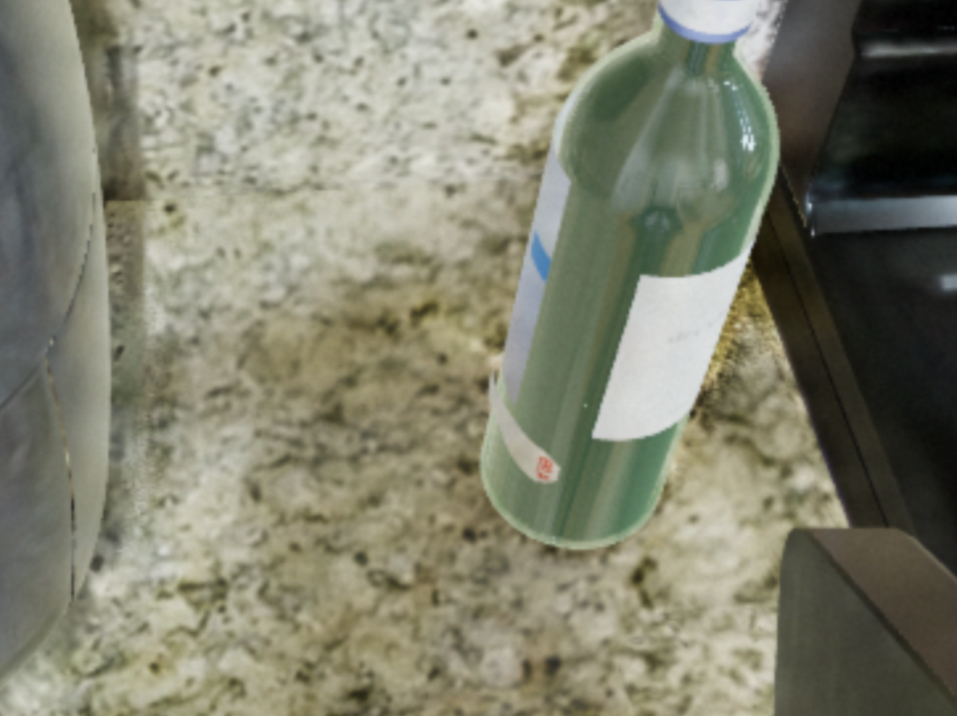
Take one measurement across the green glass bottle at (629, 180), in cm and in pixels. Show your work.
Real span ≈ 7.1 cm
Opposite edges: (547, 160), (760, 214)
Span in the image = √((760 - 547)² + (214 - 160)²) = 220 px
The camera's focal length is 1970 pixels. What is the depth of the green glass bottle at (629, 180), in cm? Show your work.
Distance from the camera = focal length · real span / span in the image = 1970 · 7.1 / 220 = 63.6 cm
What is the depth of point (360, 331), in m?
0.84
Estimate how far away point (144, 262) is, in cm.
86.3
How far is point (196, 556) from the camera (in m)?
0.77
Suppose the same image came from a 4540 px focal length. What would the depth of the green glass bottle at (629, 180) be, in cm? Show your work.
Distance from the camera = focal length · real span / span in the image = 4540 · 7.1 / 220 = 146.5 cm
